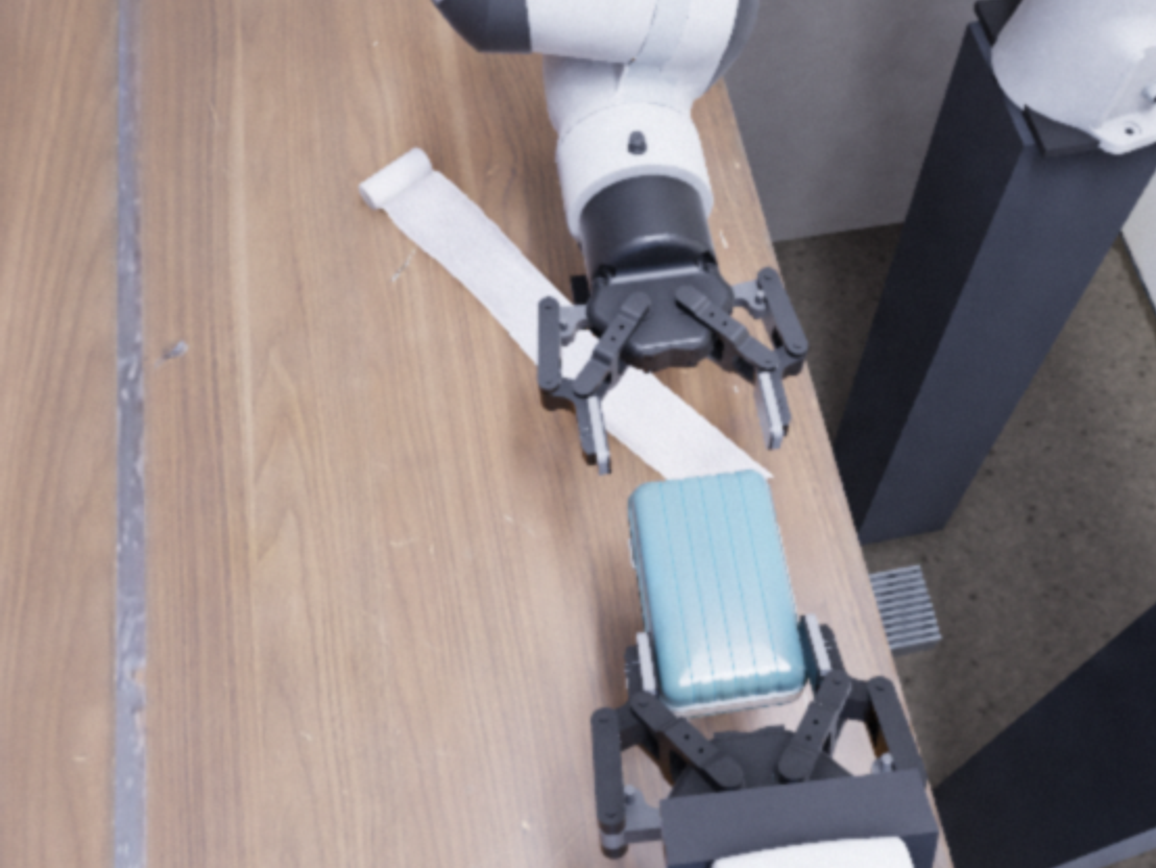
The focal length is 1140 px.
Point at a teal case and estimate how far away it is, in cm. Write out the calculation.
Location: (737, 660)
Edge pixels: (693, 475), (738, 711)
Apparent size = √((738 − 693)² + (711 − 475)²) = 240 px
Real size ≈ 11.8 cm
Distance = focal length × real size ÷ apparent size = 1140 × 11.8 ÷ 240 = 56.0 cm
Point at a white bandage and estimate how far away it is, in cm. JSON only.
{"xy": [395, 190], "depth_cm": 86.5}
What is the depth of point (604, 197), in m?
0.64
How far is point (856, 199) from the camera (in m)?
1.88
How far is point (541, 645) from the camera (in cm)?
71.8
